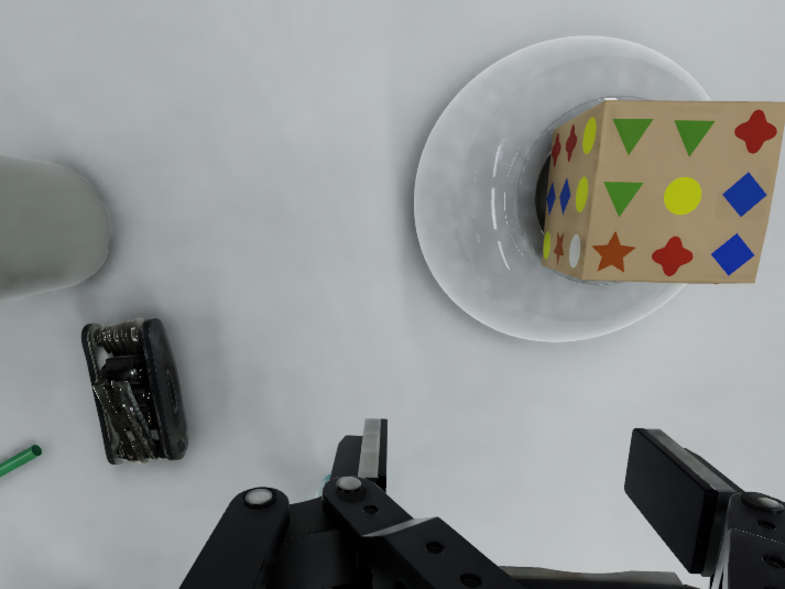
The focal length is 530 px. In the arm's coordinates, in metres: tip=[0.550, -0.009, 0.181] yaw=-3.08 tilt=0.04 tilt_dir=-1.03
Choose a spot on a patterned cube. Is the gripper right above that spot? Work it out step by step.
Patterned cube: at (716, 206)
Going straight down, the gripper lands at: (452, 337)
Gap right in the picture ~ 0.062 m
Gap up in the picture ~ 0.073 m
Picture right, in the arm's axes = (cos(yaw), sin(yaw)) = (cos(-3.08), sin(-3.08)) = (-0.998, -0.062)
Picture up, in the arm's axes = (-sin(yaw), cos(yaw)) = (0.062, -0.998)
Move = gap right * picture right + gap up * picture up = 0.062 * (-0.998, -0.062) + 0.073 * (0.062, -0.998) = (-0.057, -0.077) m
New position = tip + move = (0.550, -0.009) + (-0.057, -0.077) = (0.493, -0.086) m
Distance to move = sqrt((-0.057)**2 + (-0.077)**2) = 0.096 m
Lined up (within 0.02 m)? 0.096 >= 0.02, so no
